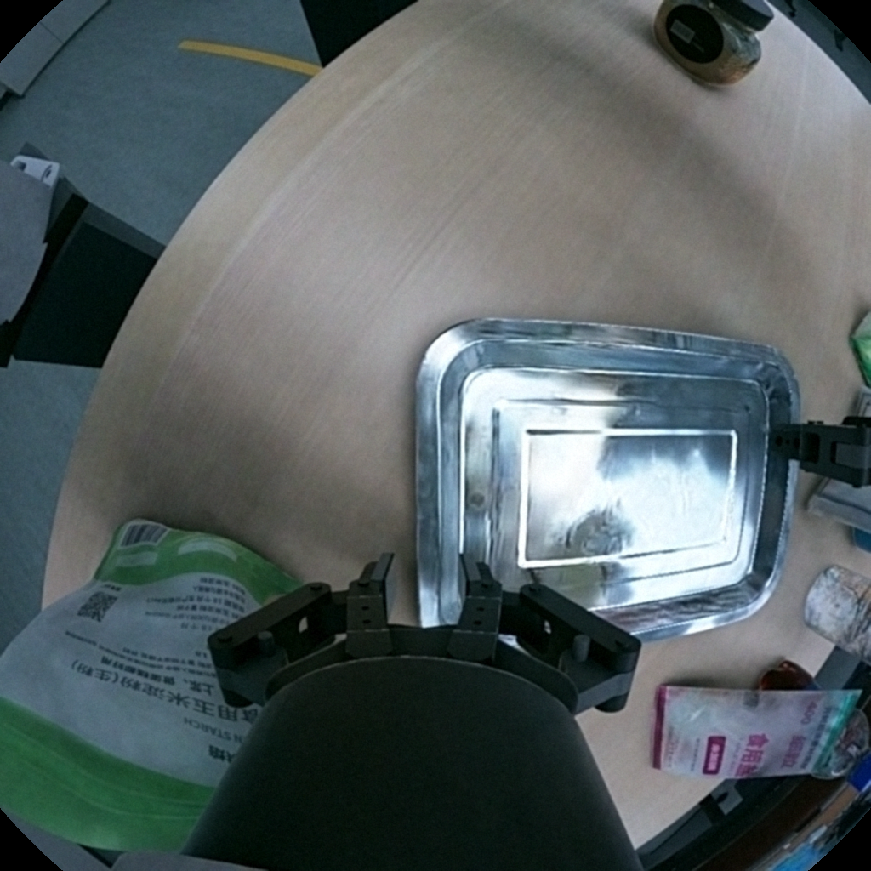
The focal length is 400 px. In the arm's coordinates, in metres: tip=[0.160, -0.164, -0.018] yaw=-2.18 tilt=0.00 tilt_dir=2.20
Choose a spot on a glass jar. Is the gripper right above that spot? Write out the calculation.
Glass jar: pixel (687, 65)
Spot straight below the gripper: (427, 570)
Error right in the picture: about 0.216 m
Error up in the picture: about 0.380 m
Picture right, in the arm's axes = (cos(yaw), sin(yaw)) = (cos(-2.18), sin(-2.18)) = (-0.572, -0.820)
Picture up, in the arm's axes = (-sin(yaw), cos(yaw)) = (0.820, -0.572)
Move = error right * picture right + error up * picture up = 0.216 * (-0.572, -0.820) + 0.380 * (0.820, -0.572) = (0.188, -0.394) m
Goal = tip + move = (0.160, -0.164) + (0.188, -0.394) = (0.348, -0.558) m
Length of the move = sqrt(0.188^2 + (-0.394)^2) = 0.437 m
Lined up (within 0.02 m)? 0.437 >= 0.02, so no
